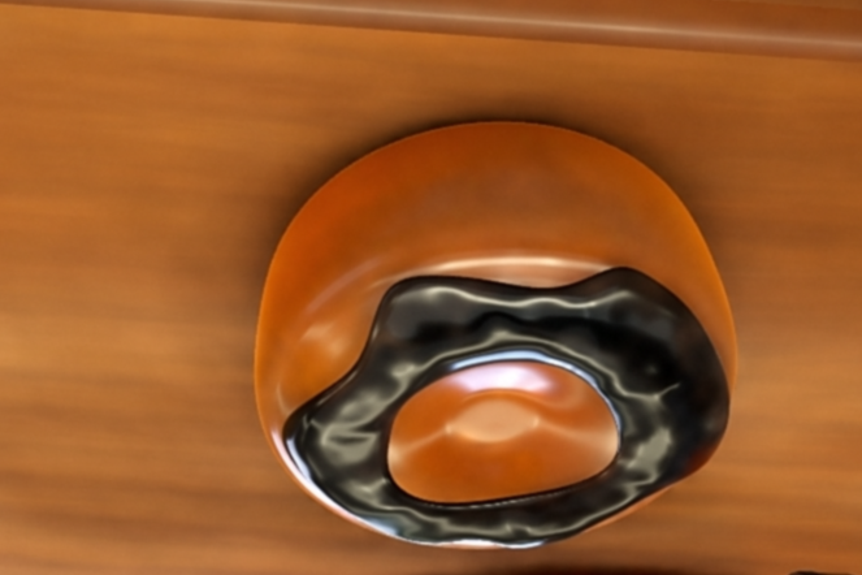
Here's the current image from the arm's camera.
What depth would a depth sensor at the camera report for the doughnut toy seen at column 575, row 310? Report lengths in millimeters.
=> 100
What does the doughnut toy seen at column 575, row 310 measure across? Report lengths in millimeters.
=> 54
